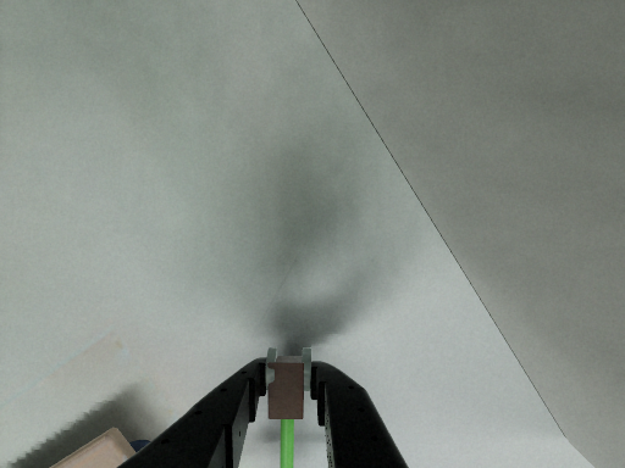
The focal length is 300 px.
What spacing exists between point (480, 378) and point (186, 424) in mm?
107

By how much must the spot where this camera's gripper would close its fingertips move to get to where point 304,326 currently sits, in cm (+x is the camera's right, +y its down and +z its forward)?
(-0.5, -1.1, 0.9)

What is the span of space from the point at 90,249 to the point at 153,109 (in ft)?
0.191

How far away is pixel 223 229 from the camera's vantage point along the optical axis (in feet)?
0.375

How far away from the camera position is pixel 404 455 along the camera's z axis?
4.85 inches

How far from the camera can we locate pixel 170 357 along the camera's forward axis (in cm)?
12.1

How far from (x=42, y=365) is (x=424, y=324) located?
0.153 meters

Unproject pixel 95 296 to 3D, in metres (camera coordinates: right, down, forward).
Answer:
(-0.085, 0.025, 0.119)

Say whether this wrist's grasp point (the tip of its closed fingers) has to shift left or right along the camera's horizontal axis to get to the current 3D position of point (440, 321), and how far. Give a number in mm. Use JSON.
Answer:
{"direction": "right", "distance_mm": 47}

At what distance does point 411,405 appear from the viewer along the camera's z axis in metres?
0.121

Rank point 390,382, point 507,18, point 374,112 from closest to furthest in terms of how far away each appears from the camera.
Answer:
point 507,18 → point 374,112 → point 390,382

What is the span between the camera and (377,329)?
11.7 cm

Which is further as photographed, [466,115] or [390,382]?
[390,382]

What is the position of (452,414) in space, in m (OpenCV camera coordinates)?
(0.055, 0.072, 0.121)

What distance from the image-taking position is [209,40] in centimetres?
10.7

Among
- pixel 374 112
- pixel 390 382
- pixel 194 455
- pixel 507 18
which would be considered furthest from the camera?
pixel 390 382

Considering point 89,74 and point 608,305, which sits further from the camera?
point 89,74

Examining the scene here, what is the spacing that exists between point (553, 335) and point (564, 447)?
86 mm

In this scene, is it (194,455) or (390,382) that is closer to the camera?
(194,455)

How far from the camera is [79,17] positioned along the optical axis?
107 millimetres

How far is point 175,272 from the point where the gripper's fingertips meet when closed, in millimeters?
63

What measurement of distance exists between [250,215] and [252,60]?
0.055m

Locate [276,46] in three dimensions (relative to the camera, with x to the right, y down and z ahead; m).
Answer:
(-0.013, -0.065, 0.106)

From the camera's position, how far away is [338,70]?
0.349 feet

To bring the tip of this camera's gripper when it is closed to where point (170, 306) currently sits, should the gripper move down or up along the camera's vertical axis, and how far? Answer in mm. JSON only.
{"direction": "up", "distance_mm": 18}

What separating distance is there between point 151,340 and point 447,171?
12.1cm

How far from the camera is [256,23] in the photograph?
10.6 centimetres
